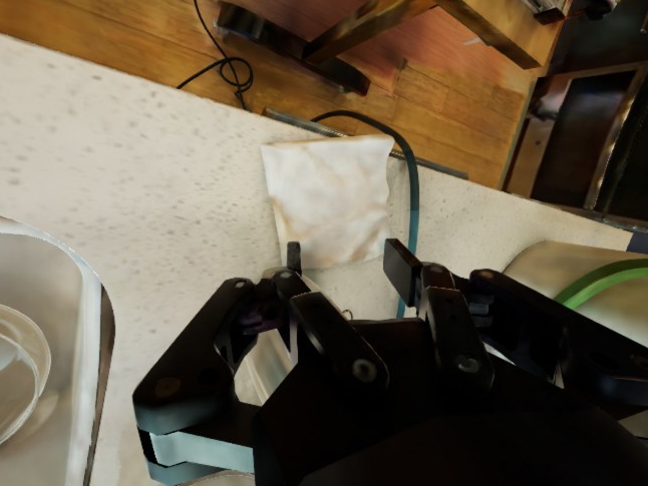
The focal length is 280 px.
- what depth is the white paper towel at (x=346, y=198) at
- The white paper towel sits 0.262 m from the camera.
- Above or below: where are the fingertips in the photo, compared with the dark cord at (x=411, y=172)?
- In the photo, the fingertips are below the dark cord at (x=411, y=172).
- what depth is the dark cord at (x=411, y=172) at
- The dark cord at (x=411, y=172) sits 0.275 m from the camera.
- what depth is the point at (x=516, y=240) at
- The point at (x=516, y=240) sits 0.398 m from the camera.
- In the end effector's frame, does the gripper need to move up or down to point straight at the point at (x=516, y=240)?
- In the gripper's frame, pointing straight at the point at (x=516, y=240) requires the gripper to move down.
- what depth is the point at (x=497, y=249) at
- The point at (x=497, y=249) sits 0.385 m from the camera.
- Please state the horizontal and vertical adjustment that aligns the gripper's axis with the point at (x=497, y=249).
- To center the point at (x=497, y=249) on the tool axis, the gripper moves 0.250 m right and 0.089 m down.
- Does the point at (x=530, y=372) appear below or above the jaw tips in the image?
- The point at (x=530, y=372) appears below the jaw tips in the image.
